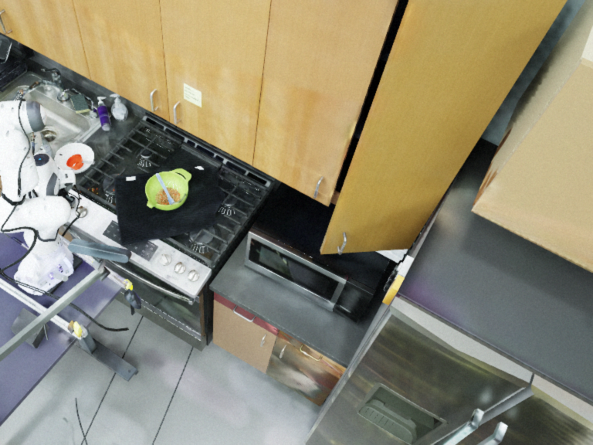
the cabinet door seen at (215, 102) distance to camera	1.93 metres.
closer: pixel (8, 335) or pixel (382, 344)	Pixel (382, 344).
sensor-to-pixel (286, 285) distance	2.37 metres.
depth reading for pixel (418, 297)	1.47 metres.
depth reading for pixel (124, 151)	2.63 metres.
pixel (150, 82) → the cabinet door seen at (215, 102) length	0.30 metres.
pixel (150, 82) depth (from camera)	2.04 metres.
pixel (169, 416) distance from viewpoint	2.86 metres.
